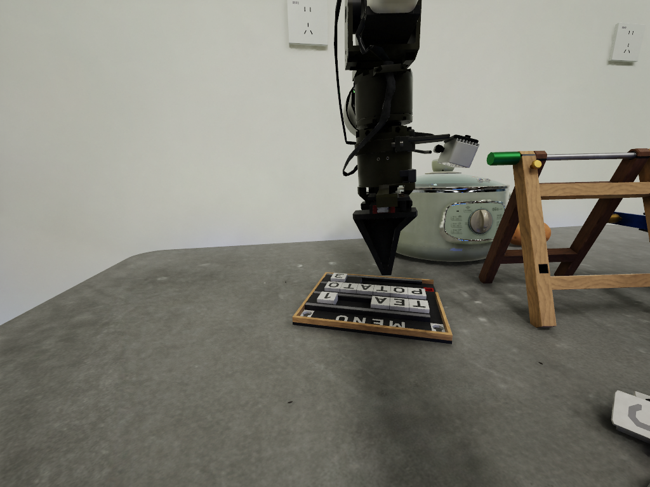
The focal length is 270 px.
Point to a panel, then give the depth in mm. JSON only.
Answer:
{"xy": [383, 301], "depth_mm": 327}

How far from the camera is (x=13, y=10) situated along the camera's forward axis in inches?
20.29

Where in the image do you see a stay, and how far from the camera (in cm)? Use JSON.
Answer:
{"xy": [626, 220], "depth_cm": 35.1}

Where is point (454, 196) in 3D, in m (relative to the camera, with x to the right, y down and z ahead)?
(0.217, -0.079, 0.459)

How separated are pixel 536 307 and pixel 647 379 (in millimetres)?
89

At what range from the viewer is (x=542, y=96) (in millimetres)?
727

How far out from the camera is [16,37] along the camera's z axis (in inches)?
20.68

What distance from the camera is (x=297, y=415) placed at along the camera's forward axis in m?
0.191

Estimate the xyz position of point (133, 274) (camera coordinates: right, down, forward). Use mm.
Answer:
(-343, 55, 488)

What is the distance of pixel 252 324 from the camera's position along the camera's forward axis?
31.2cm

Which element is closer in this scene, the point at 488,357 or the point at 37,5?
the point at 488,357

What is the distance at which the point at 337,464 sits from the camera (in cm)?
15.8

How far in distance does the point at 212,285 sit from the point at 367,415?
32.0cm

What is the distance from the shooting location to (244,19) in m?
0.578

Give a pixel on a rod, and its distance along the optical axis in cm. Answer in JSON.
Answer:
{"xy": [626, 155], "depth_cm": 31.3}

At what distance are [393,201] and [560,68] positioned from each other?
865mm

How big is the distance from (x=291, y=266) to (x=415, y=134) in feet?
1.054

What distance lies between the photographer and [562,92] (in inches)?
28.87

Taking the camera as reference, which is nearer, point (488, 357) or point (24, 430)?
point (24, 430)

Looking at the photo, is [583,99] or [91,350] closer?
[91,350]
